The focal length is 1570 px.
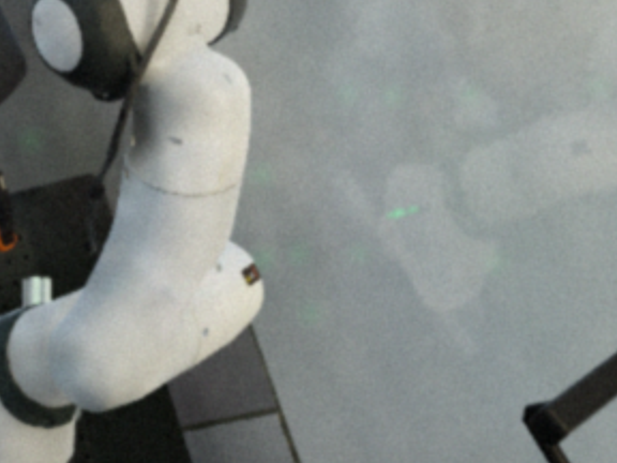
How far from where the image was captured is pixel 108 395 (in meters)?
1.46

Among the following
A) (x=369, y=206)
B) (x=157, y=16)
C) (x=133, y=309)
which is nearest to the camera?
(x=157, y=16)

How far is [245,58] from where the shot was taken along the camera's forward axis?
6.364ft

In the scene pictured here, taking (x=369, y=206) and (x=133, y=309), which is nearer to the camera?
(x=133, y=309)

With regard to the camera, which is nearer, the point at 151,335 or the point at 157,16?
the point at 157,16

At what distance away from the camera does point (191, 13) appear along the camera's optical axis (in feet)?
4.54

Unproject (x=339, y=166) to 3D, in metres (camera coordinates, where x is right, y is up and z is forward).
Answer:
(0.037, 0.078, 1.878)

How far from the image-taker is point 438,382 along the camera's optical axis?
185.9 cm

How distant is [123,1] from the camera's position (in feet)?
4.37

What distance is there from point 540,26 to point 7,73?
0.78m

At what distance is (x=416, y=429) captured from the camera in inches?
74.89

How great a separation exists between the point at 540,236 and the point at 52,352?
1.808 ft

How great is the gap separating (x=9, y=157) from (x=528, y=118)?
944mm

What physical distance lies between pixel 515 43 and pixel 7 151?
949 mm

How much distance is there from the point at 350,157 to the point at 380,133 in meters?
0.06

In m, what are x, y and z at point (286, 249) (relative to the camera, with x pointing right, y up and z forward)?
(-0.028, -0.023, 1.977)

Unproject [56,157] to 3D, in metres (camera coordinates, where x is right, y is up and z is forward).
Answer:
(-0.363, 0.106, 2.252)

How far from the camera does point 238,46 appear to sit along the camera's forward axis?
1.94m

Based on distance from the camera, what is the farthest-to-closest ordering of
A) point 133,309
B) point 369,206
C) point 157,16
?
1. point 369,206
2. point 133,309
3. point 157,16

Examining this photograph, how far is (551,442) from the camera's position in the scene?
141.7 cm

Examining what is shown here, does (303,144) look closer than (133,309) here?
No

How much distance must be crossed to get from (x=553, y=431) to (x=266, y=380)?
709mm

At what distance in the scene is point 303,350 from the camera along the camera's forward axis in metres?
2.00
